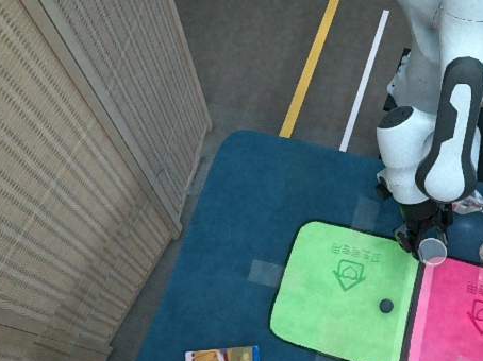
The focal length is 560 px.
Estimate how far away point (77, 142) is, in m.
1.279
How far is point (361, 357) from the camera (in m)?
1.169
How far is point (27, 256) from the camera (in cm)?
124.0
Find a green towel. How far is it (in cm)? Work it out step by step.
Pixel: (340, 305)
Endpoints: (272, 334), (406, 271)
Size in the image = √((406 - 272)² + (334 - 271)²) = 148 px
True size ≈ 32.7 cm
Depth = focal length · true size / size in the image = 560 · 32.7 / 148 = 123.7 cm
